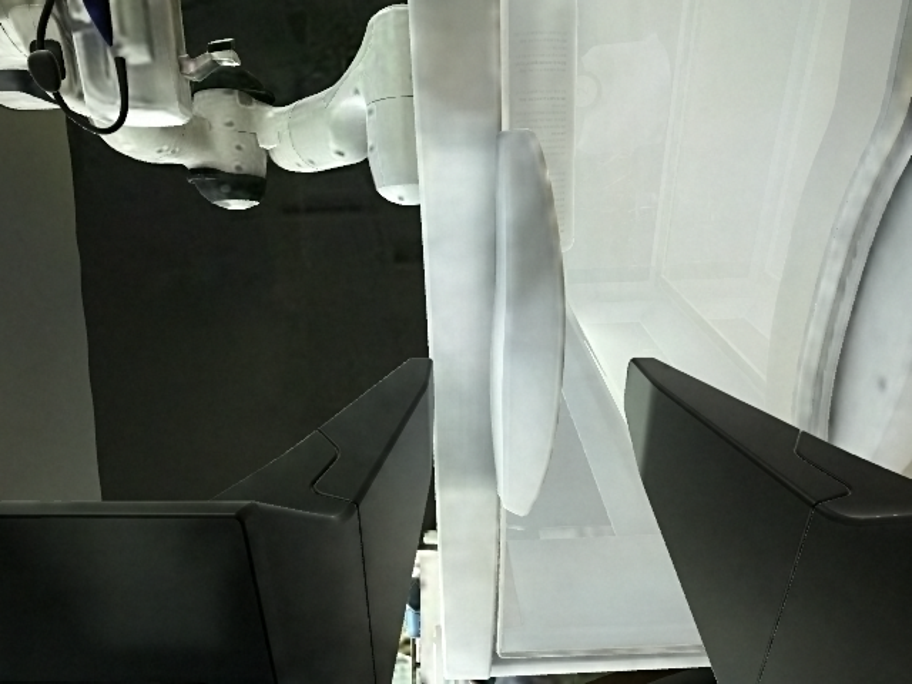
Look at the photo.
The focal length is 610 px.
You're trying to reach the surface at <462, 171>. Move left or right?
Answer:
left
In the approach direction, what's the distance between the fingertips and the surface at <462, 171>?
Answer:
~18 millimeters
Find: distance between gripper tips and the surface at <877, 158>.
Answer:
~79 millimeters
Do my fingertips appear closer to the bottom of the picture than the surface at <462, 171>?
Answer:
yes
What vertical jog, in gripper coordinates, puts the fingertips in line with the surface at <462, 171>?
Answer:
35 millimeters up
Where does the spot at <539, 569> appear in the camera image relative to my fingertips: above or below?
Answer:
below
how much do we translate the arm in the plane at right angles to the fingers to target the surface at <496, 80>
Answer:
6 millimeters left; 50 millimeters up
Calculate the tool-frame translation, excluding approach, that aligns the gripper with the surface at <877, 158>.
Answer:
66 millimeters right; 37 millimeters up
